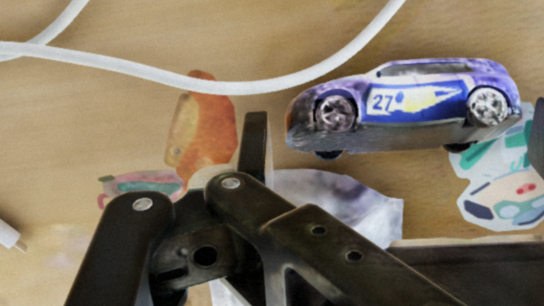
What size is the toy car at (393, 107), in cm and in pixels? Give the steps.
Actual size ≈ 6.6 cm
Edge pixels: (285, 114), (520, 101)
Apparent size = √((520 − 285)² + (114 − 101)²) = 235 px
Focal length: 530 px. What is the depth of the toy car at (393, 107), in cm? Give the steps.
Depth = focal length × actual size / apparent size = 530 × 6.6 / 235 = 14.9 cm
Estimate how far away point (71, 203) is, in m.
0.212
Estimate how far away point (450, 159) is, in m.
0.195
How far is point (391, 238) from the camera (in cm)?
19.7
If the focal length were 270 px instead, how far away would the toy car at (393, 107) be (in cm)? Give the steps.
Depth = focal length × actual size / apparent size = 270 × 6.6 / 235 = 7.6 cm
